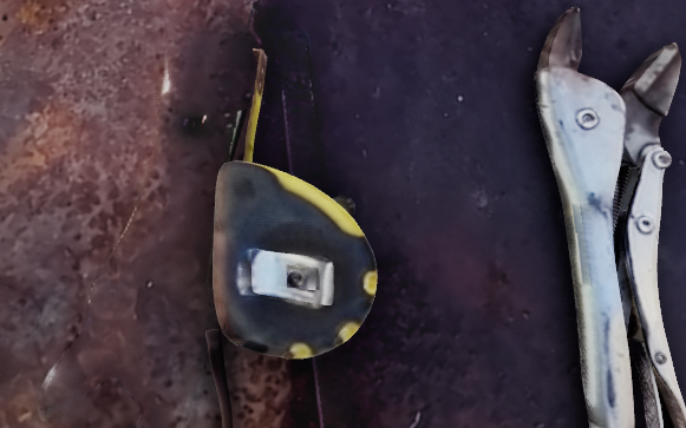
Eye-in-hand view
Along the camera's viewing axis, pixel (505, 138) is 22 centimeters out.
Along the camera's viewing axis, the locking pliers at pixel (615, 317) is 20 centimeters out.
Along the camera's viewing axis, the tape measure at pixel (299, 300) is 17 centimeters out.
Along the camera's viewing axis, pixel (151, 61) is 20 centimeters out.
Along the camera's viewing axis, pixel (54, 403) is 19 centimeters out.
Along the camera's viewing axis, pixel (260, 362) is 20 centimeters out.
